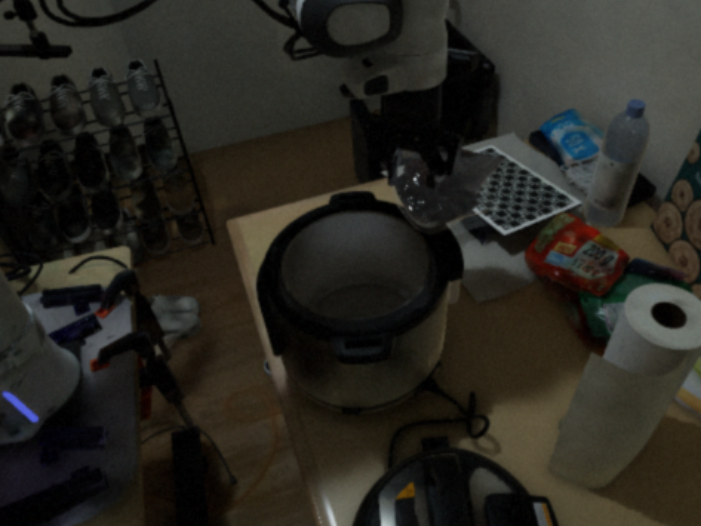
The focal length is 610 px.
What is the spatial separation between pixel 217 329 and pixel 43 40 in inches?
48.40

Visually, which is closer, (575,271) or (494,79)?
(575,271)

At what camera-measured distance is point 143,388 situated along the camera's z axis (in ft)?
3.538

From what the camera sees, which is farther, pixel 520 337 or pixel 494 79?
pixel 494 79

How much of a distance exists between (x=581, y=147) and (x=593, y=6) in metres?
0.320

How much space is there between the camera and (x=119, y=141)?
2086 mm

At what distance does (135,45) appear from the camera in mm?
2392

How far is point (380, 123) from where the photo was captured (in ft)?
2.736

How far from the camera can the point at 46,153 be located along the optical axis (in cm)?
213.0

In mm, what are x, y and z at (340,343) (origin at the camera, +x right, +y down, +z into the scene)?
(-12, 104, 796)

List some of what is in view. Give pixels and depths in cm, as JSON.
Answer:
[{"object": "clear plastic bottle", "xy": [605, 200], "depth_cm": 117.5}, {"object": "red snack bag", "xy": [597, 260], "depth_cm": 107.9}, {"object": "white paper towel roll", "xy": [678, 322], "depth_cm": 73.9}]

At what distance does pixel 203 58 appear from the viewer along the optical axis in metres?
2.513

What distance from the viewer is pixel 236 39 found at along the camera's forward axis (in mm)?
2501

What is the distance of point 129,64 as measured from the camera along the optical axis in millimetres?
2031

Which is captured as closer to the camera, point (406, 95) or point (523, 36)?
point (406, 95)

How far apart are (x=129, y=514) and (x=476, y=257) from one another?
28.90 inches

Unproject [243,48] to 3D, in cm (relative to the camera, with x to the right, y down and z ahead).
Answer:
(-44.1, -89.6, 253.6)

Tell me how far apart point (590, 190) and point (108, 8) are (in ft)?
6.278
